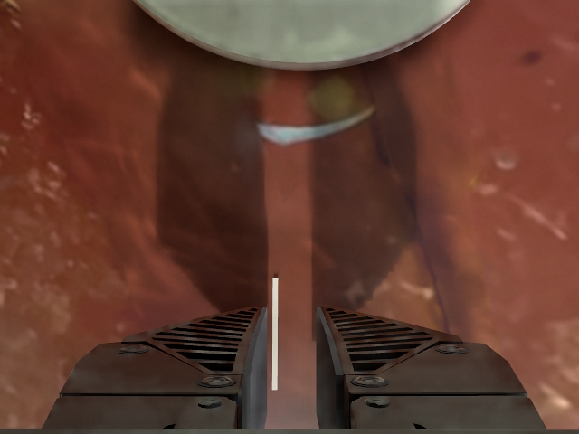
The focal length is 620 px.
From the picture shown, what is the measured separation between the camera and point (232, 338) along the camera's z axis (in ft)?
0.39

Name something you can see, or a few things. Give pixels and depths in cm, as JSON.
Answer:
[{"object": "thin white strip", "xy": [273, 292], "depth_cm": 17.7}]

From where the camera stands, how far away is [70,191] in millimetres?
178

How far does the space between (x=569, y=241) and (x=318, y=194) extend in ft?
0.24

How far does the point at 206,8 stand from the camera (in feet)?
0.55

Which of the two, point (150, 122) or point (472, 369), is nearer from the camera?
point (472, 369)

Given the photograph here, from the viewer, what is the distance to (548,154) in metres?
0.18

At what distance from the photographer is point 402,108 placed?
7.12 inches

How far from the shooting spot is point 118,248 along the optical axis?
17.8cm

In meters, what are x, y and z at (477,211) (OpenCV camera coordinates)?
(0.055, -0.002, 0.182)

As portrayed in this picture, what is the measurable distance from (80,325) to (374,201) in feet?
0.30

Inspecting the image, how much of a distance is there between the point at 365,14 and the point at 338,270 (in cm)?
7.2

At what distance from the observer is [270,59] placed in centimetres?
16.9

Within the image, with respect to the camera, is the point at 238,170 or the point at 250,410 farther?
the point at 238,170

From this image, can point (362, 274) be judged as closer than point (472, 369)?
No

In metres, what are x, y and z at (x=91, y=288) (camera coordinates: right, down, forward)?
(-0.056, 0.021, 0.178)

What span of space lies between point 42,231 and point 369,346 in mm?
109

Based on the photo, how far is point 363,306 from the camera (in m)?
0.18
